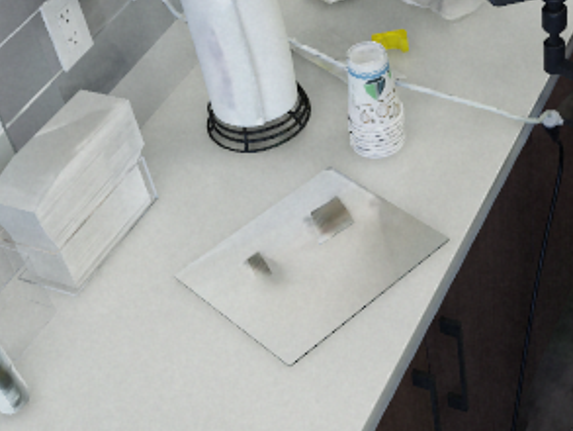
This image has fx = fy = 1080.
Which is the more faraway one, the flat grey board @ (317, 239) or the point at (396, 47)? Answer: The point at (396, 47).
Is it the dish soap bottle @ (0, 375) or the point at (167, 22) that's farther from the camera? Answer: The point at (167, 22).
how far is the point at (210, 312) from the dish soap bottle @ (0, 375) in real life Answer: Approx. 29 cm.
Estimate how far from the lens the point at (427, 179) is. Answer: Approx. 164 cm.
